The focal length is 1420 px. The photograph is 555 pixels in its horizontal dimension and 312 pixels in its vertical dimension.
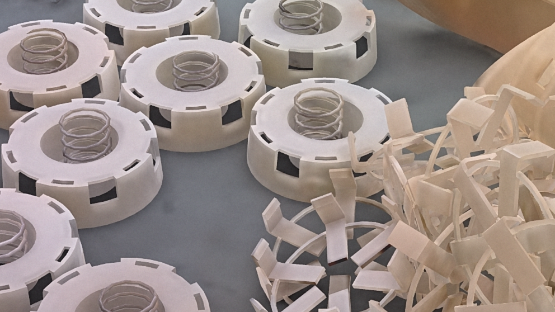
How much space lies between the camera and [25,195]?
55.3 cm

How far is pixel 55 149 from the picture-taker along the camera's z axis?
1.958 feet

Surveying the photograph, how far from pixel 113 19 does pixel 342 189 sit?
16.9cm

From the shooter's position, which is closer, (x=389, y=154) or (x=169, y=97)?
(x=389, y=154)

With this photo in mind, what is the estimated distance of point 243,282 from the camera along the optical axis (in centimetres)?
54.2

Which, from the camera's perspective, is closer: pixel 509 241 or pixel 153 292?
pixel 509 241

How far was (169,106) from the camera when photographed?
0.603m

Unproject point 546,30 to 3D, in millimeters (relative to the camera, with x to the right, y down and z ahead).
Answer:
(105, -49, 552)

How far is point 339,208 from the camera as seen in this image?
21.10 inches

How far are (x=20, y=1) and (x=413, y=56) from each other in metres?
0.201

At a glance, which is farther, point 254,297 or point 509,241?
point 254,297

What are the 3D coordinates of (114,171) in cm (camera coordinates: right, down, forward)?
(-6.5, 0.6, 56.6)

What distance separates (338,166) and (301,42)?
9.4 centimetres

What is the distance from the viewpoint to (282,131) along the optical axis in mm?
588

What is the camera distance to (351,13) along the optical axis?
667 millimetres

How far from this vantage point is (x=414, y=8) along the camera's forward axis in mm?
682

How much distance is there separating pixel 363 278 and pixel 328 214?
0.125ft

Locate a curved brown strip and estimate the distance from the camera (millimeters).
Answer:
(466, 3), 657 millimeters
